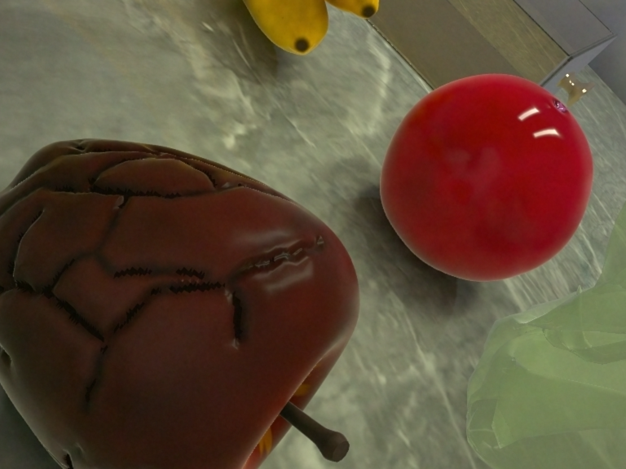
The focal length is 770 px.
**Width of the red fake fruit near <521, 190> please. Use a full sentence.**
The real width of the red fake fruit near <521, 190> is roughly 6.7 cm.

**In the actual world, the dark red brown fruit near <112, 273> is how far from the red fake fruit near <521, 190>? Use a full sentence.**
In the real scene, the dark red brown fruit near <112, 273> and the red fake fruit near <521, 190> are separated by 15.9 cm, point to point.

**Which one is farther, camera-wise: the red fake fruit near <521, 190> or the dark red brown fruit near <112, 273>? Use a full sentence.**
Of the red fake fruit near <521, 190> and the dark red brown fruit near <112, 273>, the more remote from the camera is the red fake fruit.

